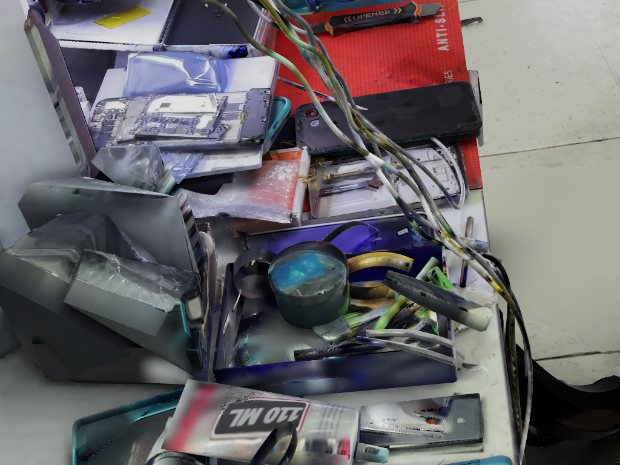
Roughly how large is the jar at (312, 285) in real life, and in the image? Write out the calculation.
Actual span: about 7.0 cm
Endpoints: (298, 242), (326, 323)
Span in the image = sqrt((326 - 298)^2 + (323 - 242)^2) = 86 px
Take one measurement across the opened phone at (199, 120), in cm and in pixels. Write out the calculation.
Actual span: about 16.4 cm
Endpoints: (90, 127), (269, 116)
Span in the image = sqrt((269 - 90)^2 + (127 - 116)^2) = 179 px
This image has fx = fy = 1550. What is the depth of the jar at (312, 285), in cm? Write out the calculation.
Distance from the camera = focal length * actual span / span in the image = 1550 * 7.0 / 86 = 126.2 cm
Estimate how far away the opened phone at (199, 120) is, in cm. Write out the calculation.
Distance from the camera = focal length * actual span / span in the image = 1550 * 16.4 / 179 = 142.0 cm
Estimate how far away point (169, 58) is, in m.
1.44
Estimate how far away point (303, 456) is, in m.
1.12
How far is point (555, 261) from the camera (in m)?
2.36
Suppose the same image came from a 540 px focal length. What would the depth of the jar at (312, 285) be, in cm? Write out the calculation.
Distance from the camera = focal length * actual span / span in the image = 540 * 7.0 / 86 = 44.0 cm
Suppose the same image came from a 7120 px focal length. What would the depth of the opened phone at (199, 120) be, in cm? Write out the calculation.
Distance from the camera = focal length * actual span / span in the image = 7120 * 16.4 / 179 = 652.3 cm
